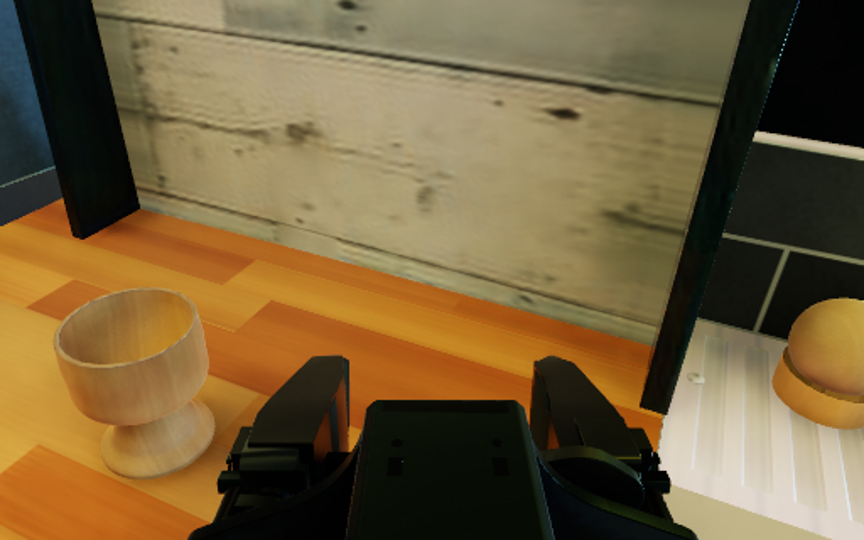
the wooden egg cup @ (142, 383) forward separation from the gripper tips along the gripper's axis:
1.7 centimeters
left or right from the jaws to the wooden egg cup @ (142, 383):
left
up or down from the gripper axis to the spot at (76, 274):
down
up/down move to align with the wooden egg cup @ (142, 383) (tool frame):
1.4 centimeters down
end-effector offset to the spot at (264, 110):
9.2 centimeters left, 4.7 centimeters up, 18.5 centimeters forward
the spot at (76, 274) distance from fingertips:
25.7 centimeters
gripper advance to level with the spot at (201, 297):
14.1 centimeters
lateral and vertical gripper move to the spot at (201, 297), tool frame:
12.3 centimeters left, 4.3 centimeters down
